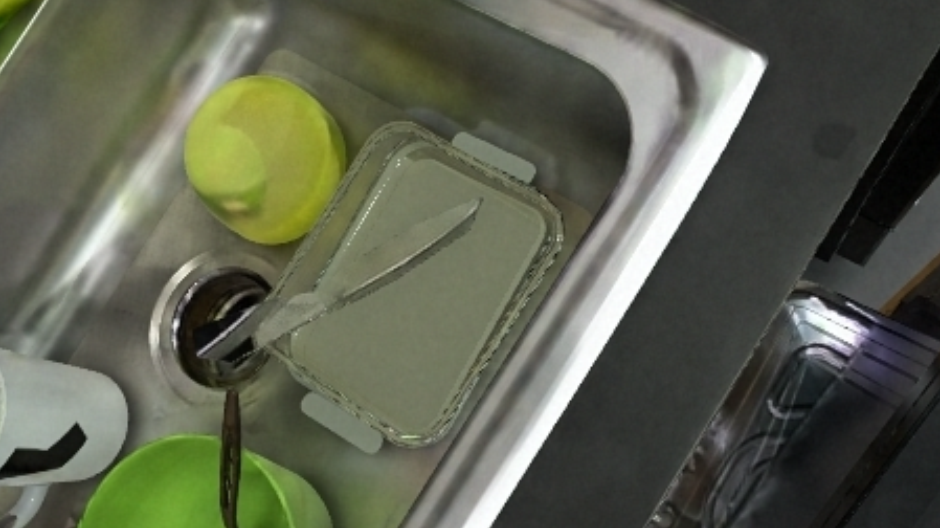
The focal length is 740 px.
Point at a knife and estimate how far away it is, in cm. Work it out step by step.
Position in the image: (373, 275)
Opposite edges: (197, 353), (472, 222)
Span in pixels = √((472 − 197)² + (353 − 222)²) = 305 px
Physical span ≈ 19.6 cm
Depth = focal length × physical span ÷ span in pixels = 740 × 19.6 ÷ 305 = 47.6 cm
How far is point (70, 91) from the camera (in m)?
0.479
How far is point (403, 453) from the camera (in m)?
0.477
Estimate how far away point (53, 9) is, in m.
0.445
